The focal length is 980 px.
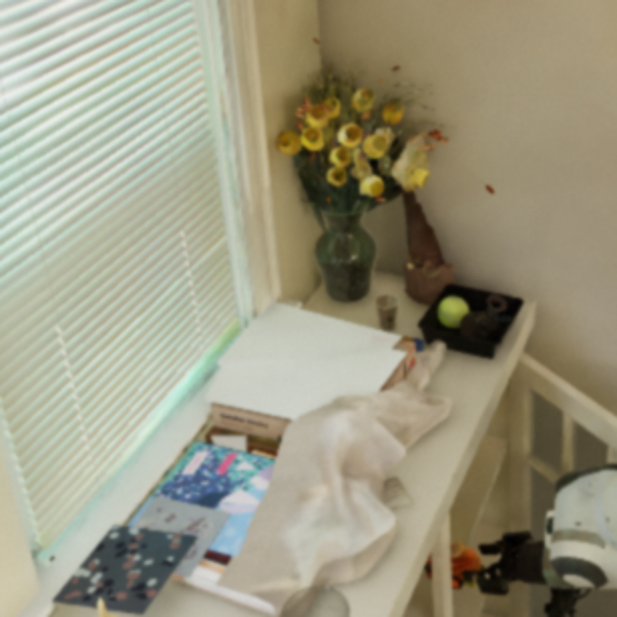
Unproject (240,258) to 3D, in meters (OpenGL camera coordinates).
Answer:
(-0.121, 0.096, -1.843)

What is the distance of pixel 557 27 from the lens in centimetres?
173.3

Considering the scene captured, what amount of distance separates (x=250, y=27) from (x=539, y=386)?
962 millimetres

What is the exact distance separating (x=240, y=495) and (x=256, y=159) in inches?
22.79

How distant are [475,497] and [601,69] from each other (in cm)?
96.4

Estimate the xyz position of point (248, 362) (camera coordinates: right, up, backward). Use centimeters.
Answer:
(-10.0, -9.1, -178.4)

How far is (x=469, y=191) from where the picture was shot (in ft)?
6.59

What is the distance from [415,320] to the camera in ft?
6.74

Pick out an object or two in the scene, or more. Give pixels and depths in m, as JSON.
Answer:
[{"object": "dark book", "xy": [145, 567], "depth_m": 1.488}, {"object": "blue book", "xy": [216, 473], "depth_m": 1.643}, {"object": "cloth towel", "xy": [346, 449], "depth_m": 1.603}]

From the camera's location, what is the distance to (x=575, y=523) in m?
1.65

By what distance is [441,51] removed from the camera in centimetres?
186.4

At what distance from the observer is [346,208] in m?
2.05

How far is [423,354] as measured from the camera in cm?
187.3

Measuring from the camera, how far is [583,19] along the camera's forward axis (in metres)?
1.70

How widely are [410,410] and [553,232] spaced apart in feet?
1.76
